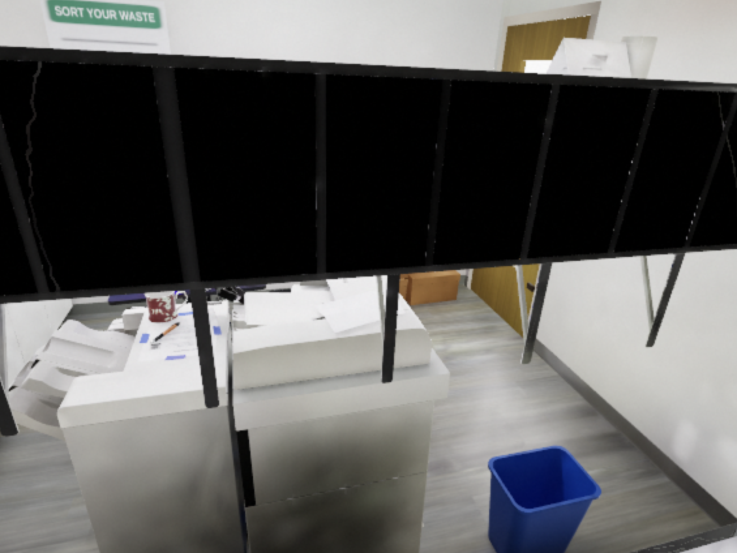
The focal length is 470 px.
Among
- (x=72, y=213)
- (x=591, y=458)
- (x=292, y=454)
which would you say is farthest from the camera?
(x=591, y=458)

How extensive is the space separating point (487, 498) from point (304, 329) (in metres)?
1.454

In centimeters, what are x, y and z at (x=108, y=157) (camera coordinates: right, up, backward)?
(-43.8, 20.1, -80.0)

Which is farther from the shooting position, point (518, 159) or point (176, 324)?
point (176, 324)

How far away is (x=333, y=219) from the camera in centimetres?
94.5

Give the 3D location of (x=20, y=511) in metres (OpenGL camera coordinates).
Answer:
(-1.499, -1.014, -2.018)

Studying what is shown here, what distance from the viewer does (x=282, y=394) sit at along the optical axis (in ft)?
3.964

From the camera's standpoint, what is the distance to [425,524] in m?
2.016

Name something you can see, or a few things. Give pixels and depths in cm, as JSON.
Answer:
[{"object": "waste bin", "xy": [549, 519], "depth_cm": 172.0}, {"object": "white paper sheet", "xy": [174, 347], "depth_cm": 142.9}, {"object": "red cup", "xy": [166, 305], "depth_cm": 155.2}, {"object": "white tapered container", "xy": [643, 51], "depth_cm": 121.5}]

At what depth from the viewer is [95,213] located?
82.9 cm

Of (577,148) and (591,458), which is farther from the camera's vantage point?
(591,458)

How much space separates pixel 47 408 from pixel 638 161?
5.629 feet

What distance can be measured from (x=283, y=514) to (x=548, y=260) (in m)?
1.033

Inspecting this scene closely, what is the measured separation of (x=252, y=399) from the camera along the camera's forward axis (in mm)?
1186

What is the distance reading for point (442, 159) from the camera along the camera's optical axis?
3.128 ft

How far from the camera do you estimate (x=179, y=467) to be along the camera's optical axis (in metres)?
1.320

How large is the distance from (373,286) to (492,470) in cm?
91.6

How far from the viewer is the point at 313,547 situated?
144.4cm
